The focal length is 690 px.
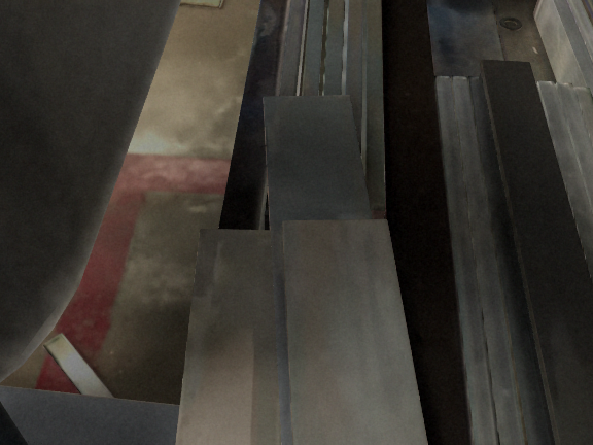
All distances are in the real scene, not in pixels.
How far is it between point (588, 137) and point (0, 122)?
0.371m

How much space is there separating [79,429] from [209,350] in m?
0.605

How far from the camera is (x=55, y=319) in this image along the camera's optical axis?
9.6 centimetres

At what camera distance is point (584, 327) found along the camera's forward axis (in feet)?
0.955

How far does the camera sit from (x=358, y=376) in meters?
0.261

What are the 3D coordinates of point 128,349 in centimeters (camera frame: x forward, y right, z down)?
(121.1, -30.0, 22.6)

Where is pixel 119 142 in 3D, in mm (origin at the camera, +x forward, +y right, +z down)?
(105, -27, -12)

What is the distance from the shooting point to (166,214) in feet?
4.659

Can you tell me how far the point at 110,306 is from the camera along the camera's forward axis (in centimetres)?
126.8

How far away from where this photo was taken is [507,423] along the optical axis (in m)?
0.273

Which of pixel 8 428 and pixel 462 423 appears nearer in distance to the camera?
pixel 462 423

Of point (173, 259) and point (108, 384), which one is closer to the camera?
point (108, 384)

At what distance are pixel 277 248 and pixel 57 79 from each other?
0.231m

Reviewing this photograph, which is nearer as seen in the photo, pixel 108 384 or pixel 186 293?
pixel 108 384

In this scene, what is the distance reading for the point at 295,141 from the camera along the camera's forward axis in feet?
1.154

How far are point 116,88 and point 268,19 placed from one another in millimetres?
422

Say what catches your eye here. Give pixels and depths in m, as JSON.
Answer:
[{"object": "grey metal strip", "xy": [587, 379], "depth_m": 0.275}, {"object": "flat metal strip", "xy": [351, 330], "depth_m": 0.274}]

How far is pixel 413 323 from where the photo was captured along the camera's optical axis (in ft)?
0.993
